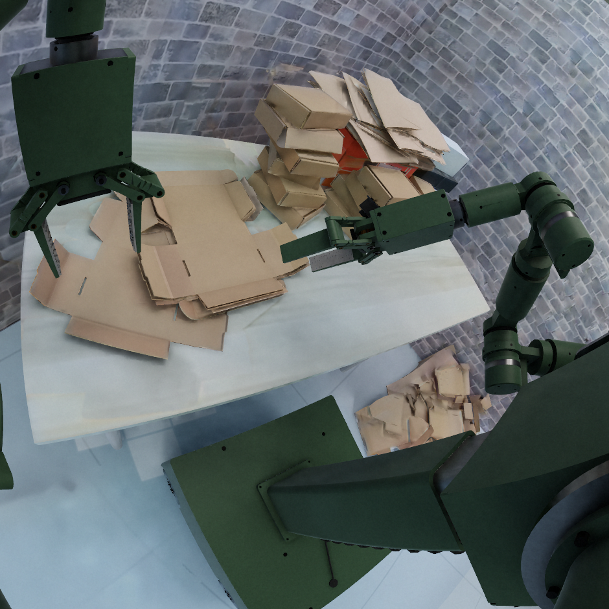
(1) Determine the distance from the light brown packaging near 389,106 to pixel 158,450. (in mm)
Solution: 1218 millimetres
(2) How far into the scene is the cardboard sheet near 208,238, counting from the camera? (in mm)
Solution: 532 millimetres
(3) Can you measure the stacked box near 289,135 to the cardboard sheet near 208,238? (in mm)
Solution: 224 millimetres
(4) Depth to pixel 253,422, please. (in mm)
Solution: 1171 millimetres
